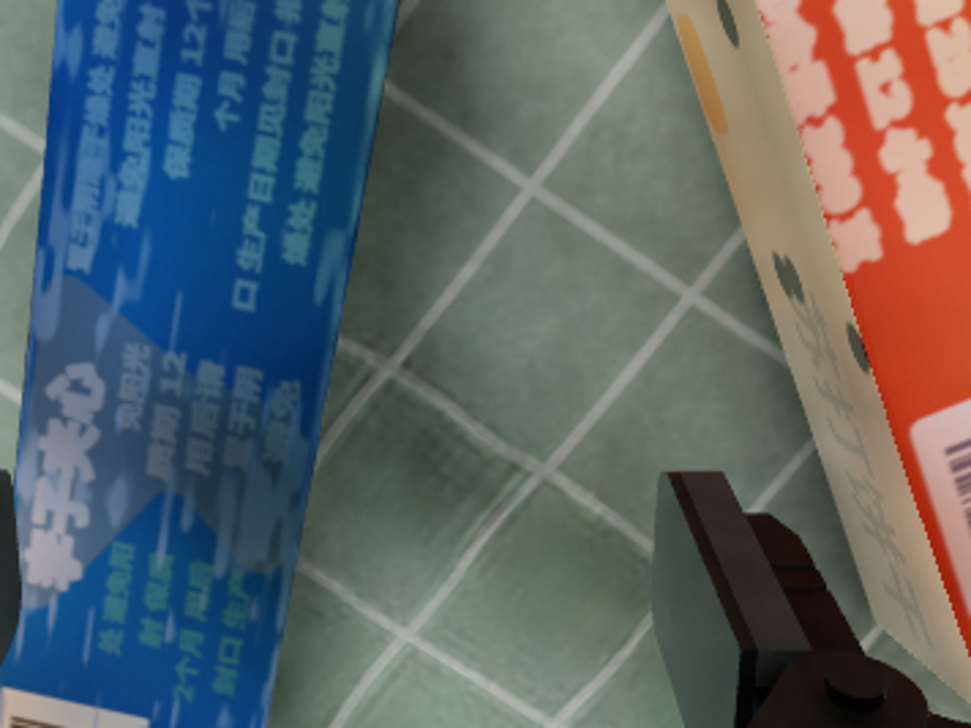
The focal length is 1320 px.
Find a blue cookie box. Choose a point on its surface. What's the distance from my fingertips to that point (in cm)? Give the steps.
Where the fingertips would meet: pixel (336, 526), depth ≈ 16.3 cm
Blue cookie box: pixel (175, 284), depth ≈ 20.1 cm
Forward = object depth - fingertip depth = 20.1 - 16.3 = 3.8 cm
Right of the fingertips ≈ -2.6 cm
Down from the fingertips ≈ -2.6 cm
Total distance = √(forward² + right² + down²) = √(3.8² + (-2.6)² + (-2.6)²) = 5.3 cm
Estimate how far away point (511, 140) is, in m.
0.247
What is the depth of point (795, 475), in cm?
26.4
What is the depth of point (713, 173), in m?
0.249
